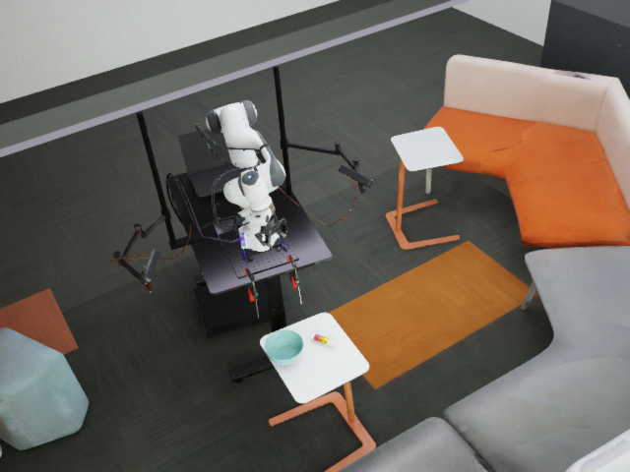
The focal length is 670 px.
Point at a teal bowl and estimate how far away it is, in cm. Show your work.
Position in the image: (282, 344)
Edges: (263, 347), (302, 347)
Span in the image = 302 − 263 = 39 px
Physical span ≈ 17.1 cm
Distance from the camera = focal length × physical span ÷ span in the image = 670 × 17.1 ÷ 39 = 293.8 cm
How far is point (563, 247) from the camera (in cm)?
376.9
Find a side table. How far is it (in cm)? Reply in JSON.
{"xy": [436, 151], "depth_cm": 407.4}
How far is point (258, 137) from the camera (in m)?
2.65
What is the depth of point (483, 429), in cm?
279.2
